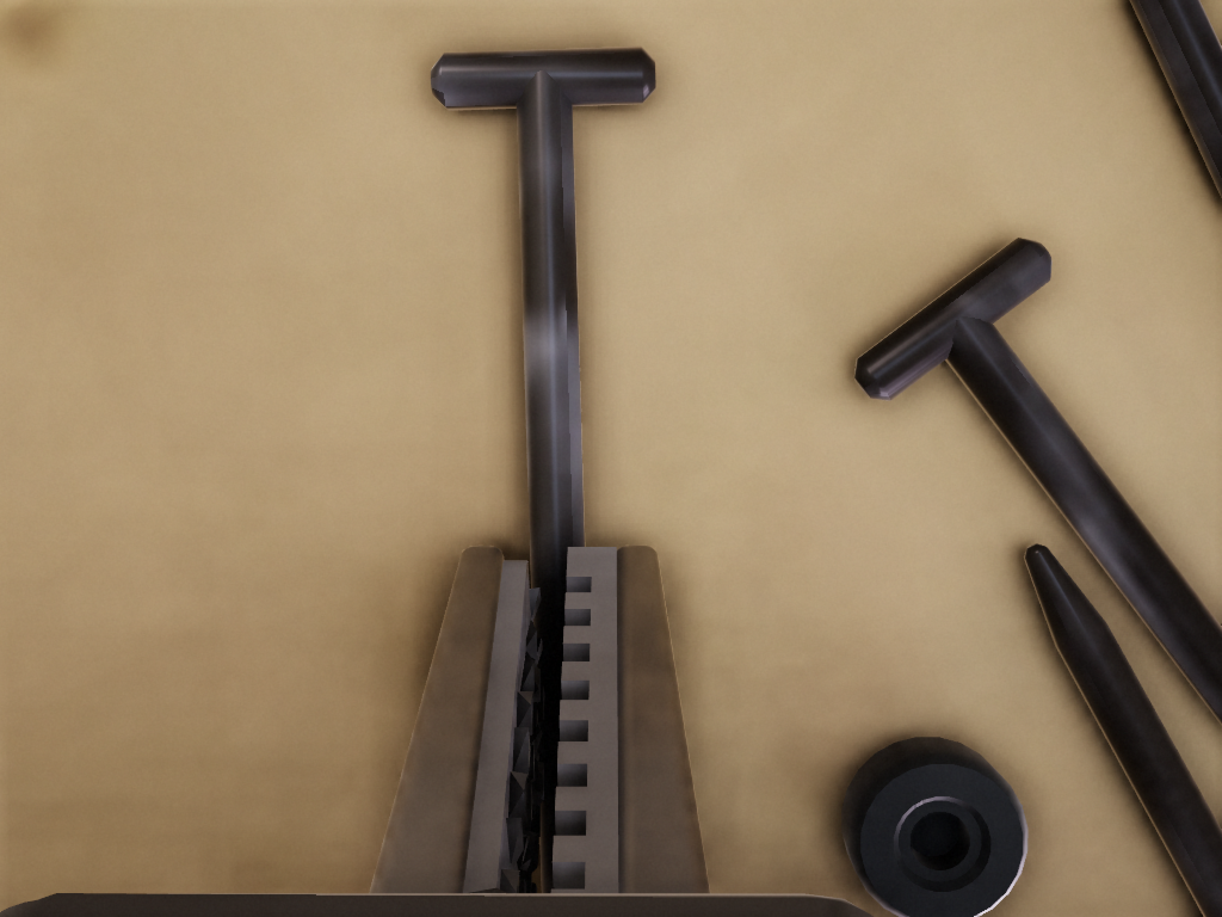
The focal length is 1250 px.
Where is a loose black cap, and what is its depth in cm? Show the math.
Pixel: (951, 825)
Edges: (841, 826), (1027, 826)
Apparent size = 1027 − 841 = 186 px
True size ≈ 1.6 cm
Depth = focal length × true size ÷ apparent size = 1250 × 1.6 ÷ 186 = 10.8 cm
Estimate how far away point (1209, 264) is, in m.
0.111
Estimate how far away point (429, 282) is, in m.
0.114
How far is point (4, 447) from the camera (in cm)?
11.6
